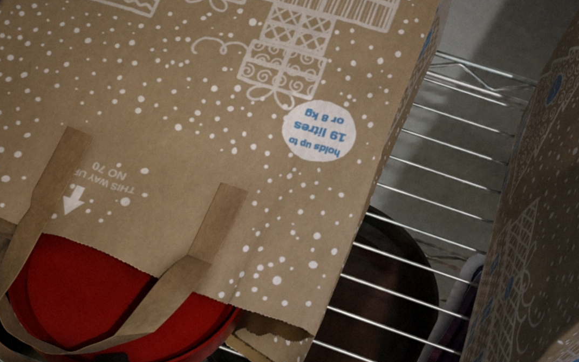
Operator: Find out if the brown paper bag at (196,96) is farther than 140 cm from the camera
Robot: Nope.
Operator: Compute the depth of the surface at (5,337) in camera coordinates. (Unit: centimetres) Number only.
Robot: 102.0
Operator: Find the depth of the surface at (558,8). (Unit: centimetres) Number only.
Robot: 106.2
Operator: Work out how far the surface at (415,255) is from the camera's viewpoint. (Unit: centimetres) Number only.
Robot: 112.4
